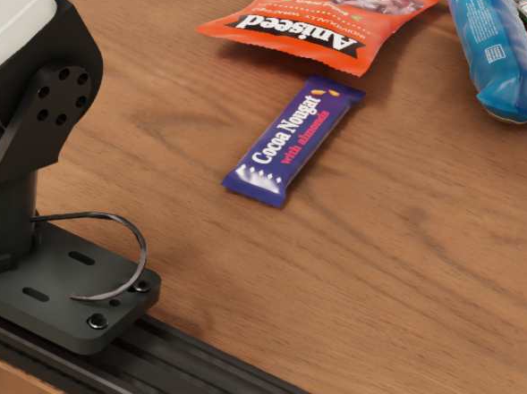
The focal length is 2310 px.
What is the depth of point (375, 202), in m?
1.364
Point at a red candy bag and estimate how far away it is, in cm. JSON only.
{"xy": [301, 14], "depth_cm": 146.8}
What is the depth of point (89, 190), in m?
1.336
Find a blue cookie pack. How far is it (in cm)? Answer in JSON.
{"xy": [495, 11], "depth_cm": 148.9}
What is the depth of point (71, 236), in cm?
122.3
